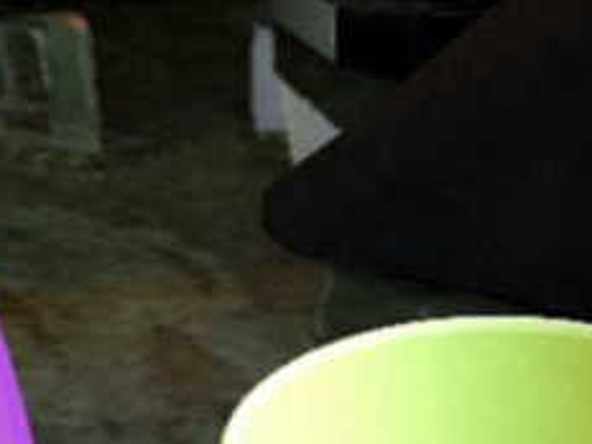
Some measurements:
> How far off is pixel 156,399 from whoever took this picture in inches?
Pixel 156,399 sits about 15 inches away.
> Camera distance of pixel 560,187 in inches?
Depth: 17 inches.
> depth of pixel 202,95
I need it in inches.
Pixel 202,95 sits about 27 inches away.
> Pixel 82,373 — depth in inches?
The depth is 15 inches.
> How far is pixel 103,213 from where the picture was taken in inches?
Pixel 103,213 sits about 20 inches away.
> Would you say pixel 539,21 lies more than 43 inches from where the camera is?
No.
